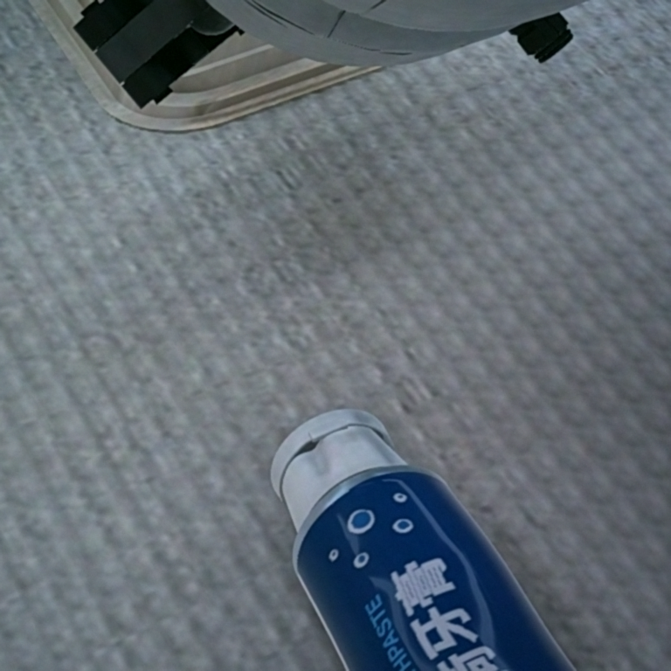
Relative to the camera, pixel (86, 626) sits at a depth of 46.5 cm.
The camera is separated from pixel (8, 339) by 53.5 cm.
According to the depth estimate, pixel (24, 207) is 57.4 cm from the camera.
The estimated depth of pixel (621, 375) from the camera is 51.0 cm.
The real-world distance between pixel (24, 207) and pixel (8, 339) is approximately 5.3 cm.
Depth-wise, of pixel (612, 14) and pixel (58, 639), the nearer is pixel (58, 639).
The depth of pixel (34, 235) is 56.5 cm.
